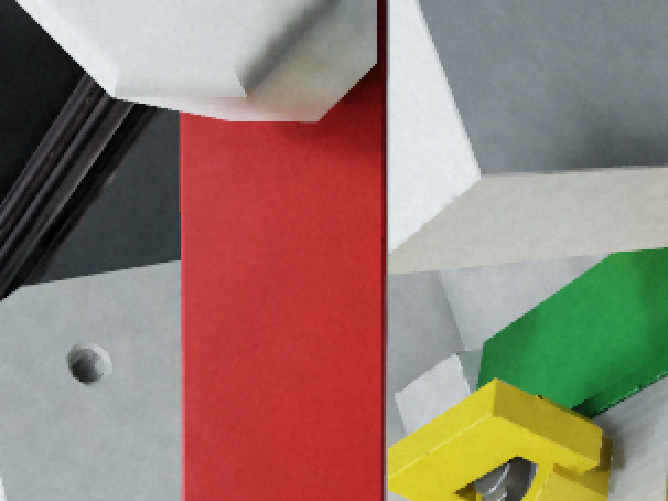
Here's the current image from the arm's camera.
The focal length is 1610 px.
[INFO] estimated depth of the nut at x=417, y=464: 274 millimeters
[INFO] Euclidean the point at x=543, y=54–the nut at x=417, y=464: 98 millimeters
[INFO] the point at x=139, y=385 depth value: 327 millimeters
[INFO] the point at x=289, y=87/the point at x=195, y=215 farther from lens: The point at x=195, y=215
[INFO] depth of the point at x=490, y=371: 334 millimeters
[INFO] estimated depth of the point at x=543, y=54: 198 millimeters
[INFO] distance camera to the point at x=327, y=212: 125 millimeters
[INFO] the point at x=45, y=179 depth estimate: 562 millimeters
